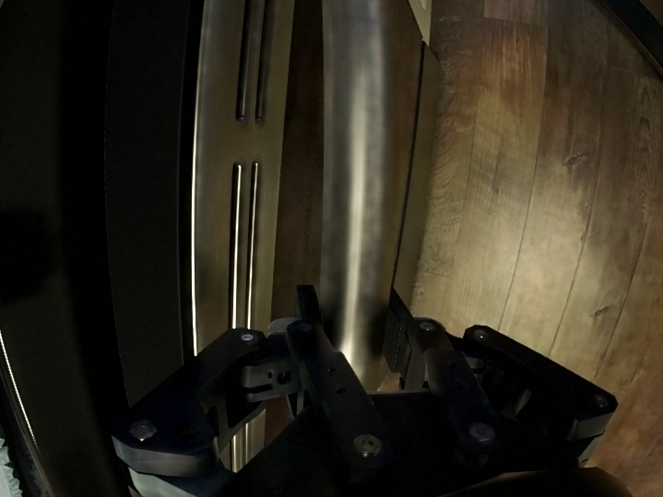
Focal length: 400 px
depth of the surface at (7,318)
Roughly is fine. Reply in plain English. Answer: About 10 centimetres.
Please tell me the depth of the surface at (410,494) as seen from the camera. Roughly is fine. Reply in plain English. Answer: Approximately 6 centimetres.
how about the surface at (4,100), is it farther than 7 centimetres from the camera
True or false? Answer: True.
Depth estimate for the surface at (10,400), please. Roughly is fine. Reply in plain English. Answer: Somewhere near 12 centimetres.
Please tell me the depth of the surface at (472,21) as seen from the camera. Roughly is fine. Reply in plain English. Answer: Somewhere near 79 centimetres.
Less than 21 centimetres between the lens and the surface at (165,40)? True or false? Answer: True.
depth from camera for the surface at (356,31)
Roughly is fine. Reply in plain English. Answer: About 11 centimetres from the camera.
